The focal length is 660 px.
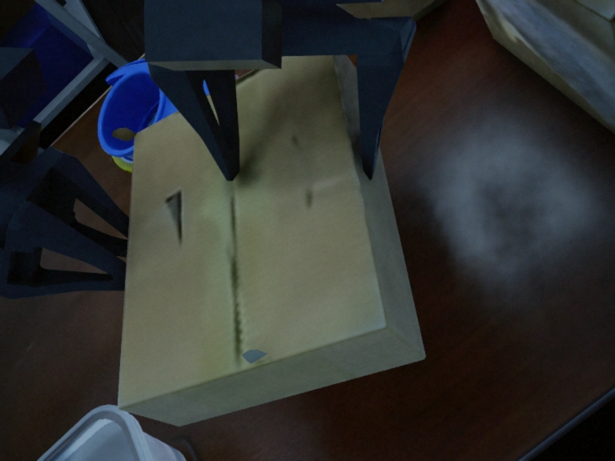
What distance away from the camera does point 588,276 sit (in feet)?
1.254

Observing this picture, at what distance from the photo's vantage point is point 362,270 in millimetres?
297

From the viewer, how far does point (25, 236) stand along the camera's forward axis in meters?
0.356

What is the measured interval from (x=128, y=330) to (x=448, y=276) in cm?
20.3

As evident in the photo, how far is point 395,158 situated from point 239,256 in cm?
18.8

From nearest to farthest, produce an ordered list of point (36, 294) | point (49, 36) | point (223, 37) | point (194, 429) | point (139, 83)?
point (223, 37)
point (36, 294)
point (194, 429)
point (139, 83)
point (49, 36)

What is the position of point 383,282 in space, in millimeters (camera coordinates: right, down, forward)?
(34, 24, 296)

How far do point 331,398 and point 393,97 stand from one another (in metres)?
0.233

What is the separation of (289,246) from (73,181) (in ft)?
0.507

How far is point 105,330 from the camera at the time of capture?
568mm

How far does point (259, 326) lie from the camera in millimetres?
315

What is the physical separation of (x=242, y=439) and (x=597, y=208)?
0.279 m

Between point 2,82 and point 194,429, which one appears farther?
point 194,429

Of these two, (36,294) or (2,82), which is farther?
(36,294)

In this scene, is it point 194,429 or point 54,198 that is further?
point 194,429

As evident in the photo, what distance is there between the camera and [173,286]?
1.174 ft

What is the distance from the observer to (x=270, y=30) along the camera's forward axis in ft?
0.734

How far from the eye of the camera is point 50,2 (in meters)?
1.798

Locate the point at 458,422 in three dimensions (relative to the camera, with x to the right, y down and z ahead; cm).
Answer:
(8.9, 11.4, 38.7)

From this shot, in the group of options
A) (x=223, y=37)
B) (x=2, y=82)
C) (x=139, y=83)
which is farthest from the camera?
(x=139, y=83)

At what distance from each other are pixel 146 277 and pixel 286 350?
0.370 feet

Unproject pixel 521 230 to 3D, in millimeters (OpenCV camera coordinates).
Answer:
(135, 0, 414)

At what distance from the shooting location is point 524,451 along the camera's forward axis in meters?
0.363
